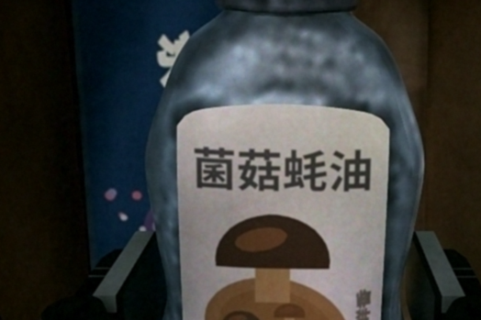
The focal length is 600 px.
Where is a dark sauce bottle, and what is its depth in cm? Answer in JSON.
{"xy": [285, 128], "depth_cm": 13.0}
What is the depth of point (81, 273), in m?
0.221
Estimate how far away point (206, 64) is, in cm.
13.1
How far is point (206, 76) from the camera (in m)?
0.130
